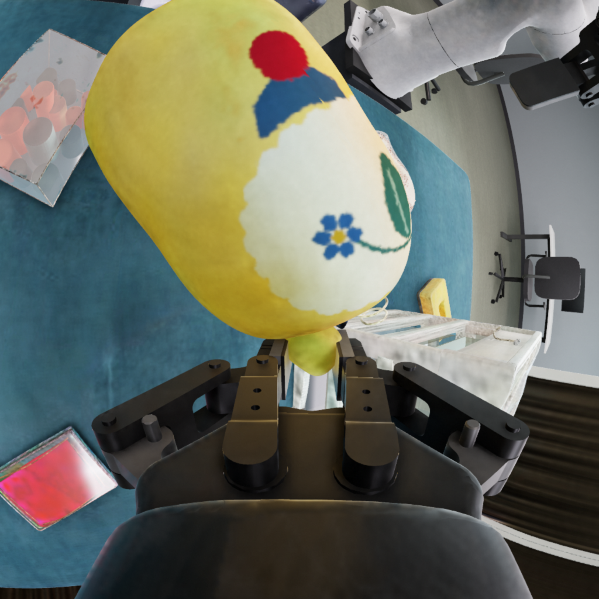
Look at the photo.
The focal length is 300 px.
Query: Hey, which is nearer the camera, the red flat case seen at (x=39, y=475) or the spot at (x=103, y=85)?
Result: spot at (x=103, y=85)
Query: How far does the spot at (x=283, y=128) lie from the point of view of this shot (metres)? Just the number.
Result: 0.076
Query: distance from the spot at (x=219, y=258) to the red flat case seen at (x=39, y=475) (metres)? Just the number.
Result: 0.288
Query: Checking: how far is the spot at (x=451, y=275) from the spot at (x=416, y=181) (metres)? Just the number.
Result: 0.237
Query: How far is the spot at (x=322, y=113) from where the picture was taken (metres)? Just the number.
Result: 0.077
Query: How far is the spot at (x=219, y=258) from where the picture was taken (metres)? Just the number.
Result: 0.096
